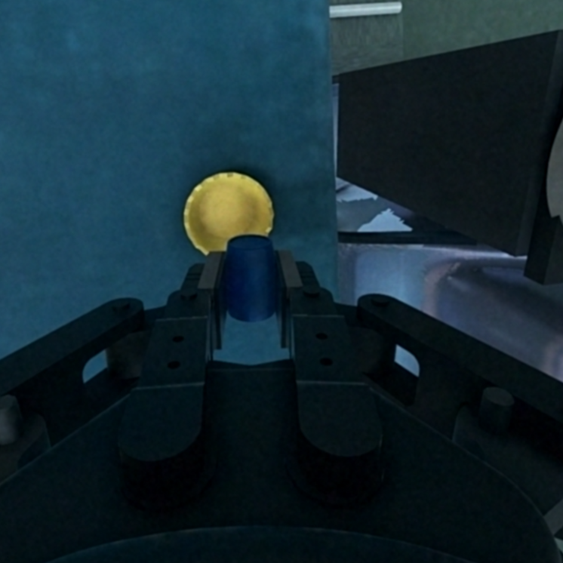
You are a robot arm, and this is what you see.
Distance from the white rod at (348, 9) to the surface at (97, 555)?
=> I'd say 100.8 centimetres.
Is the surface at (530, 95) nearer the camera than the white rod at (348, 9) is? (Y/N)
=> Y.
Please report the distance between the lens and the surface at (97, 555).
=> Somewhere near 2.8 centimetres.
